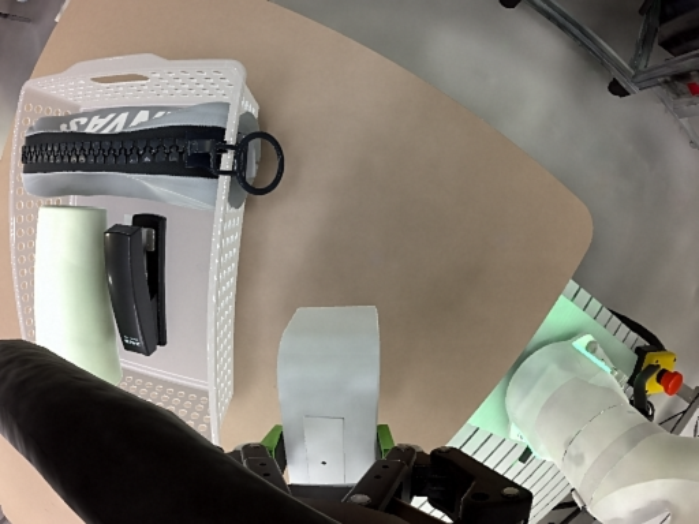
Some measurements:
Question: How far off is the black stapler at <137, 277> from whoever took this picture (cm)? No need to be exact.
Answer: 24cm

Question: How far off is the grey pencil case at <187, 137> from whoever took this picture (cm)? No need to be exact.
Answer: 18cm

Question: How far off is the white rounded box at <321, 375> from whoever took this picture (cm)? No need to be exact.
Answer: 15cm

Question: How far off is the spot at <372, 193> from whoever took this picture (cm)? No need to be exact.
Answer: 27cm

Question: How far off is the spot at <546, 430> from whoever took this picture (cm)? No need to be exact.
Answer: 33cm

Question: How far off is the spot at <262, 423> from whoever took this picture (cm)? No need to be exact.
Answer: 32cm

